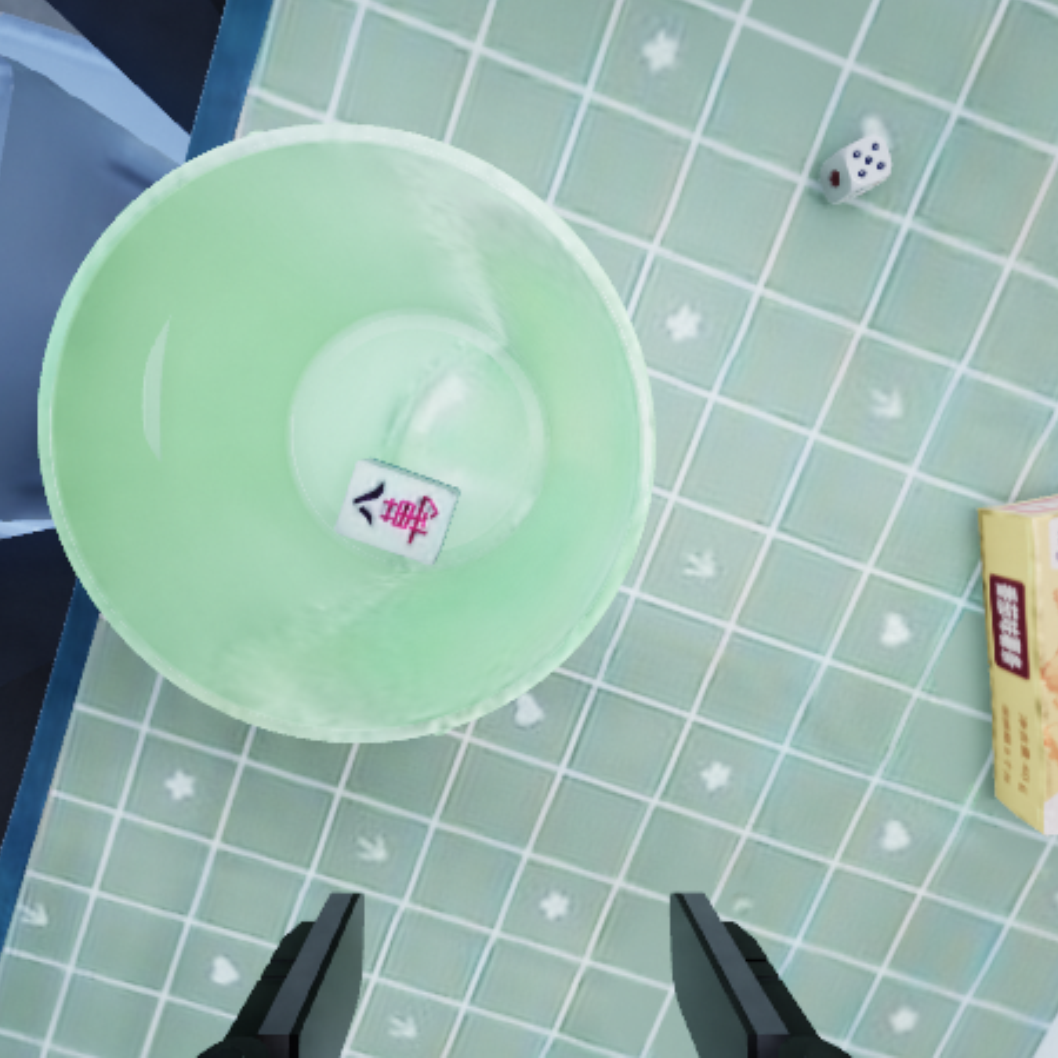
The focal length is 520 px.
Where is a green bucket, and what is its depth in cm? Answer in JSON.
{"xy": [511, 382], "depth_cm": 23.2}
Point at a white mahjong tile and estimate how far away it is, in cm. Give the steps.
Location: (393, 501)
Edge pixels: (345, 493), (448, 527)
Apparent size = √((448 − 345)² + (527 − 493)²) = 108 px
True size ≈ 4.4 cm
Depth = focal length × true size ÷ apparent size = 520 × 4.4 ÷ 108 = 21.2 cm
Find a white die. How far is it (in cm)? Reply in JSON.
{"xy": [847, 168], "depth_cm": 20.8}
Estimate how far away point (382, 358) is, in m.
0.231
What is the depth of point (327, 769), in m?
0.257
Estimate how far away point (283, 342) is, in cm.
20.3
